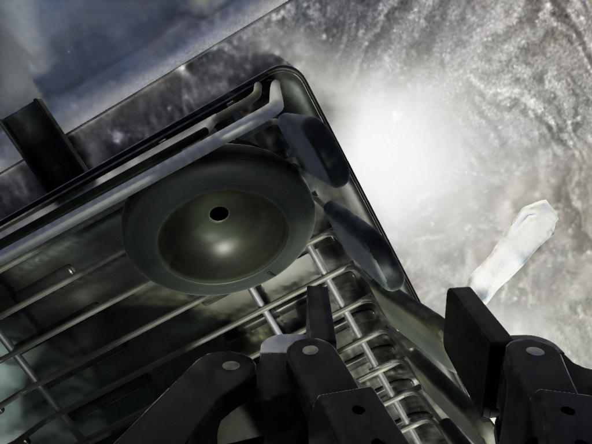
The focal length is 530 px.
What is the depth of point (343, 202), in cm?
32.2
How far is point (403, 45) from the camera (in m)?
0.327
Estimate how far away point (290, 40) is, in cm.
32.4
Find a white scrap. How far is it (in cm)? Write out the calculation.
Position in the image: (534, 226)
Endpoints: (500, 238), (525, 262)
Size in the image = √((525 − 500)² + (262 − 238)²) = 35 px
Physical size ≈ 2.3 cm
Distance from the camera = focal length × physical size ÷ size in the image = 530 × 2.3 ÷ 35 = 34.8 cm
